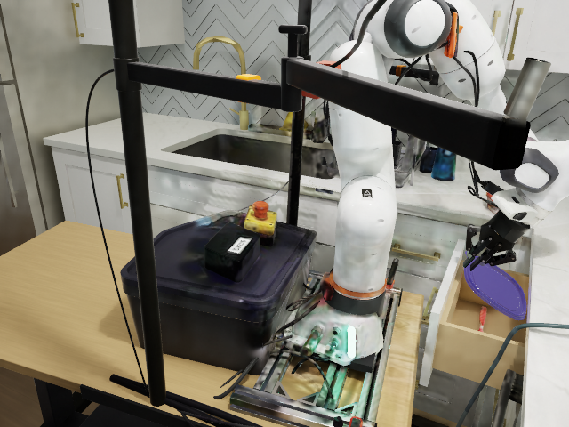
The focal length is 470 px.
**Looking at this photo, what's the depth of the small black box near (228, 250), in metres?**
I'd say 0.98 m.

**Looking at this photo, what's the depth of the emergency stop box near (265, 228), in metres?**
I'd say 1.10 m.

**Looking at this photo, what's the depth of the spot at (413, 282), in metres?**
I'd say 1.52 m.

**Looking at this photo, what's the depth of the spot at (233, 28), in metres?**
I'd say 2.18 m.

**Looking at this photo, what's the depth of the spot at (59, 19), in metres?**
I'd say 2.09 m.

